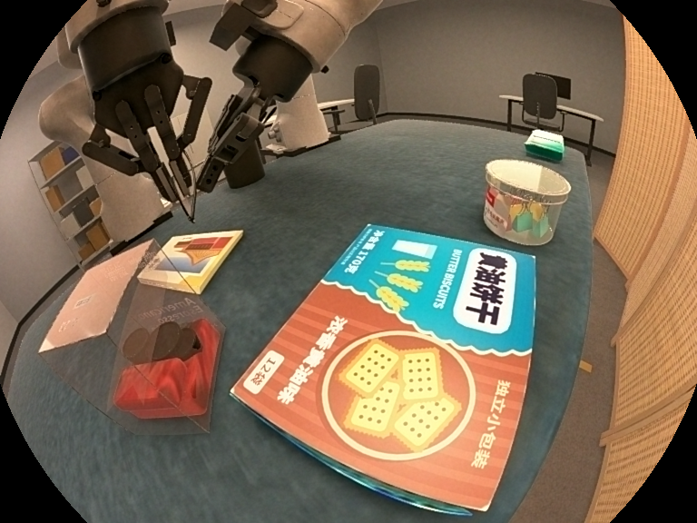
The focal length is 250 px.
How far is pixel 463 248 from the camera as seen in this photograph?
16.8cm

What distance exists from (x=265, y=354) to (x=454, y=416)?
0.10 meters

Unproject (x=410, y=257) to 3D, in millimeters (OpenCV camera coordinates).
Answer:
(42, -3, 169)

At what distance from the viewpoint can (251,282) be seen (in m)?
0.24

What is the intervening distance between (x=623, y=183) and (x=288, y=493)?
1892mm

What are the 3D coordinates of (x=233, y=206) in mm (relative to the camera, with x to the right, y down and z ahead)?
(-204, -98, 414)

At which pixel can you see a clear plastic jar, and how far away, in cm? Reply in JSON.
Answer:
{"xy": [516, 212], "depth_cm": 20.7}

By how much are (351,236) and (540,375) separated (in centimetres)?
22.2

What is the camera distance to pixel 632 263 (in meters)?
0.80

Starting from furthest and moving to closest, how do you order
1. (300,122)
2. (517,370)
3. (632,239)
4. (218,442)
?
1. (632,239)
2. (300,122)
3. (218,442)
4. (517,370)

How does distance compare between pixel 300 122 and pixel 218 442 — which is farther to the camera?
pixel 300 122

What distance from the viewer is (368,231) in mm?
203

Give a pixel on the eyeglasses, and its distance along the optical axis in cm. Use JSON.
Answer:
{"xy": [189, 207], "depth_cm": 22.4}

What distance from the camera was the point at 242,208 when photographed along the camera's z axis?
39.8 cm

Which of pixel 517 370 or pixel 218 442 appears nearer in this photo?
pixel 517 370

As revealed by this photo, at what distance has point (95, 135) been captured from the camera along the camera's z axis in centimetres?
11.4

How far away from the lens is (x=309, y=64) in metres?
0.20

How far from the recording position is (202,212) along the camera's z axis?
0.43 meters

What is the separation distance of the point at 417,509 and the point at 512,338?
0.337ft
